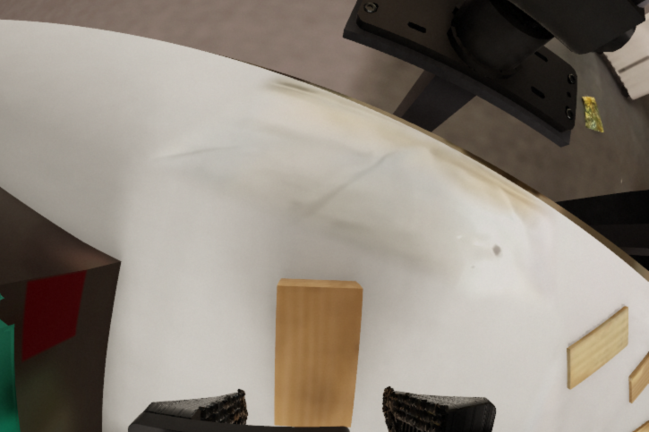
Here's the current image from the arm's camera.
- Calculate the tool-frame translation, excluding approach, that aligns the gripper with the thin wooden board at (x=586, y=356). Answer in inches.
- 10.3 inches right / 0.9 inches down.
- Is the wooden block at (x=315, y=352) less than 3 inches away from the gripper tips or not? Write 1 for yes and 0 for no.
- 1
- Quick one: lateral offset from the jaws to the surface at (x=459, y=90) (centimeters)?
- 13.4 centimeters right.
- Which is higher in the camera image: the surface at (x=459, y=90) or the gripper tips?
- The surface at (x=459, y=90).
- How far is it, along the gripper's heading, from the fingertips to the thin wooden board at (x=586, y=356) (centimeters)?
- 5.0 centimeters.
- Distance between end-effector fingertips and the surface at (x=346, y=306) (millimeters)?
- 60 millimeters.
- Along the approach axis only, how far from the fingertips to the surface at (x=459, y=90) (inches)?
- 3.3 inches.
